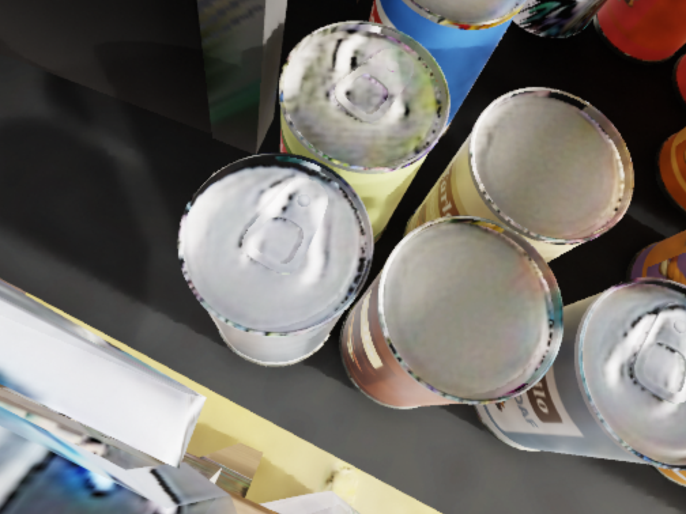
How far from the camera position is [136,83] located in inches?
8.88

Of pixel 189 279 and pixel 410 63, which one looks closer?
pixel 189 279

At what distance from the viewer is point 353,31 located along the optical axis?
0.555 ft

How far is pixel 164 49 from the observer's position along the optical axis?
195mm

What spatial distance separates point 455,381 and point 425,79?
9.4 centimetres

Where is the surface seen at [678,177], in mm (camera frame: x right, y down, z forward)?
(165, -39, 257)

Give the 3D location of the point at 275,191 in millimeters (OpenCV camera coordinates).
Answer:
(-19, -19, 149)

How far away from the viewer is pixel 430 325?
0.471 ft

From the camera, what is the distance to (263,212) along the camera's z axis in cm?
14.5

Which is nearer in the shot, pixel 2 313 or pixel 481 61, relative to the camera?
pixel 2 313

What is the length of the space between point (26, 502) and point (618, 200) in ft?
0.562

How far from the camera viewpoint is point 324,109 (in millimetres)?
159

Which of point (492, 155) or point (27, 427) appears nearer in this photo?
point (27, 427)

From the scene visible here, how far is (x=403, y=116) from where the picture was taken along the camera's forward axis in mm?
162

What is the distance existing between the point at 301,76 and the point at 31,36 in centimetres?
13.7

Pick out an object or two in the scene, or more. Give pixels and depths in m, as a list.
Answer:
- white flat box (51, 350): 0.132 m
- silver topped can (300, 234): 0.147 m
- brown plain topped can (459, 286): 0.148 m

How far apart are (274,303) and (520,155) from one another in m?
0.090

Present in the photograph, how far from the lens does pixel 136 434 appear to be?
13.3 centimetres
